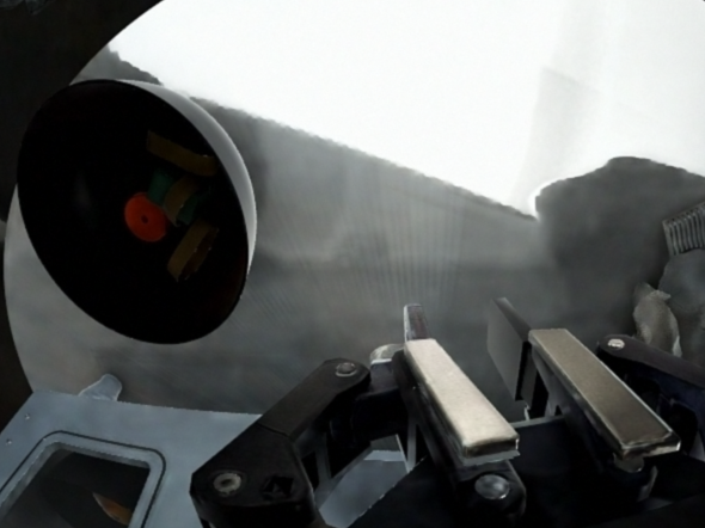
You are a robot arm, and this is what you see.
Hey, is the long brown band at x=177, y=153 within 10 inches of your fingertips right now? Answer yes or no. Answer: Yes
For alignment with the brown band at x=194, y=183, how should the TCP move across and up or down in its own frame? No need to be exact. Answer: Approximately 5 inches to the left and 2 inches up.
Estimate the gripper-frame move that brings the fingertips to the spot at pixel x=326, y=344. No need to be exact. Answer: Using the gripper's own axes, the move from the fingertips to the spot at pixel x=326, y=344 is 2 inches to the left, 3 inches down and 6 inches forward.
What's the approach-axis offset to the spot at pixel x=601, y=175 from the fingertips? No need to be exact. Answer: Estimated 4 inches.
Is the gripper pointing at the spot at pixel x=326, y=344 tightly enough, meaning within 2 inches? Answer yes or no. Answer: No
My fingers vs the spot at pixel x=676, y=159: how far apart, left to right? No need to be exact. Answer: It's 6 inches to the right.
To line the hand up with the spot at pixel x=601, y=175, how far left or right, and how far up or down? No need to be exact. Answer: 4 inches to the right and 2 inches up should do it.
